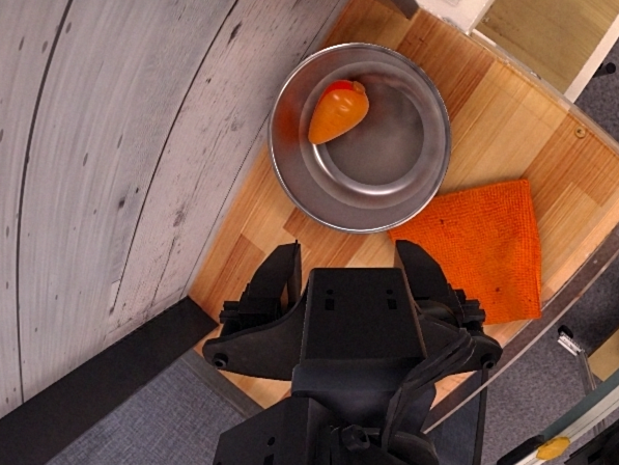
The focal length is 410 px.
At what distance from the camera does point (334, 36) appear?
Somewhere near 10.9 in.

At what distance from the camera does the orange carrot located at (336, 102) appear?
Somewhere near 10.0 in.

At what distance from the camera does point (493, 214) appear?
Somewhere near 10.2 in.

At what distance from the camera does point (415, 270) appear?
Somewhere near 6.1 in.

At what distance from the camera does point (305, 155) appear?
Somewhere near 11.8 in.

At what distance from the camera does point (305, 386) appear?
Somewhere near 3.1 in.

